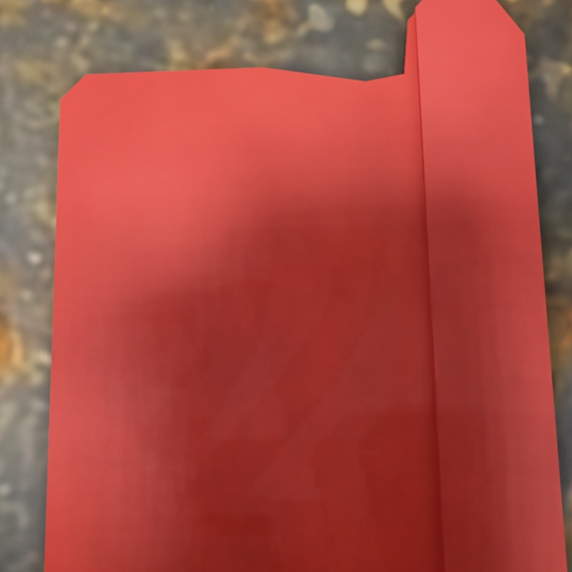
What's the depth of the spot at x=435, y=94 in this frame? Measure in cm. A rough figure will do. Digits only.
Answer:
11
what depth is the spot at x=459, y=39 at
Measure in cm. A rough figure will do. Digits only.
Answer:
11
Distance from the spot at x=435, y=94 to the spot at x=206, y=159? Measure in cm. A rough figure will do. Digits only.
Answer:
4
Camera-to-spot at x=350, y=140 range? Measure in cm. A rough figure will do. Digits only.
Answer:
11
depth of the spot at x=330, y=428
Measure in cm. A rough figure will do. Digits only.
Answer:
11
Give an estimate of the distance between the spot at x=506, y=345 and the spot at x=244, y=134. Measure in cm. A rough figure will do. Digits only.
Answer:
5
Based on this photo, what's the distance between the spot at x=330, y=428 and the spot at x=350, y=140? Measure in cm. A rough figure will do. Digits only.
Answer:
4
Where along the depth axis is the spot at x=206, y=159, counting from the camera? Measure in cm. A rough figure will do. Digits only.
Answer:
11
